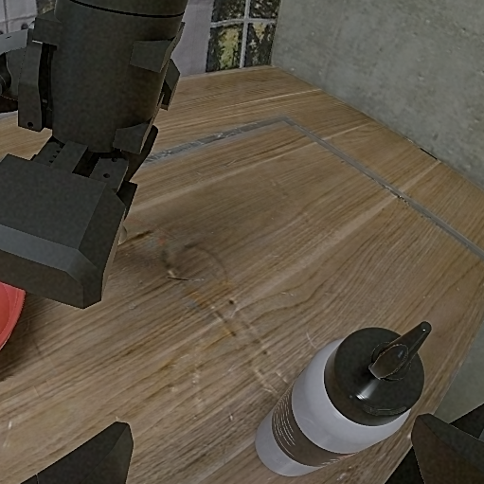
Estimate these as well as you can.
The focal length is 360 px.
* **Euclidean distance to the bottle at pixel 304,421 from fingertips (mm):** 82
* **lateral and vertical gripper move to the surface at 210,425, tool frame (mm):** left: 39, then down: 128
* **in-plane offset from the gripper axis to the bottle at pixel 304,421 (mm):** right: 20, then down: 48
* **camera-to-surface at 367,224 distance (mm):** 480
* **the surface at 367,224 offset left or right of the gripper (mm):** right: 157
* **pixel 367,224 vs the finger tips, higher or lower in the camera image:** higher
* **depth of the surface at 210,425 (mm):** 244
